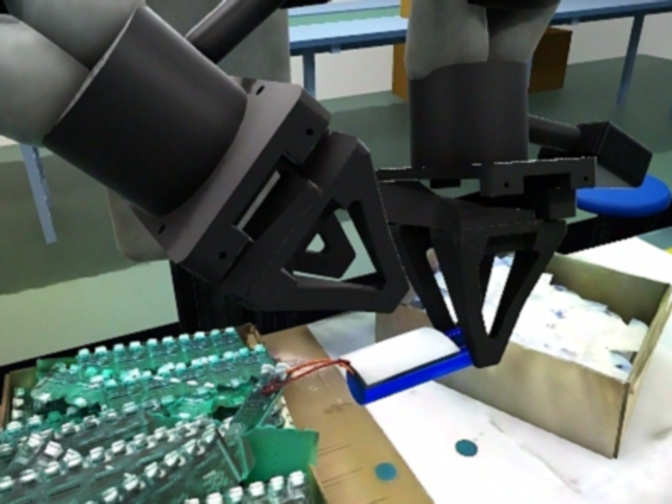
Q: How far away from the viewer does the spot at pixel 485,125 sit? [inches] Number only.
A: 10.8
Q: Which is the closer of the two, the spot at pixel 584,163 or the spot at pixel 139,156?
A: spot at pixel 139,156
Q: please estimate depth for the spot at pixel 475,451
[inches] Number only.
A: 19.5
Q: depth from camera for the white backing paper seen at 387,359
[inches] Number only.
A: 11.2
